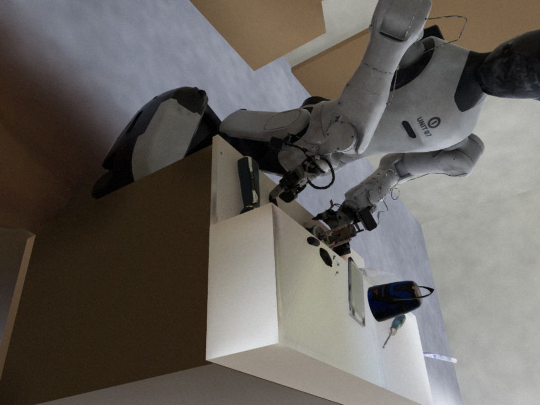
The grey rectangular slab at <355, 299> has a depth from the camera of 4.0 feet.
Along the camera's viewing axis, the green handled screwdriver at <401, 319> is 4.7 feet out.
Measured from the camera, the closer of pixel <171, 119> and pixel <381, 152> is pixel <381, 152>.
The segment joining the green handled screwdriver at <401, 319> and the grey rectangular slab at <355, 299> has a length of 0.9 feet.
